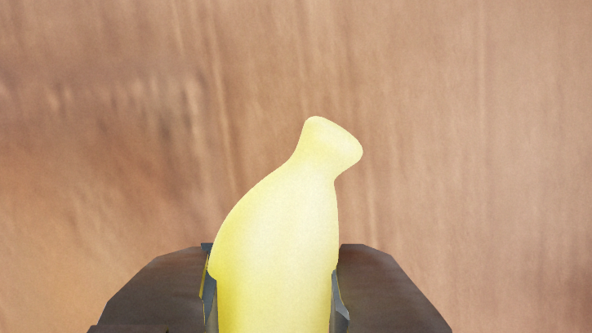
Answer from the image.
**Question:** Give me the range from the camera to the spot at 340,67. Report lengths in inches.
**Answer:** 6.7

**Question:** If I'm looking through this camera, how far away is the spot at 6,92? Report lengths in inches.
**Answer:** 6.9

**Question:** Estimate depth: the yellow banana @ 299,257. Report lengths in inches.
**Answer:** 4.9

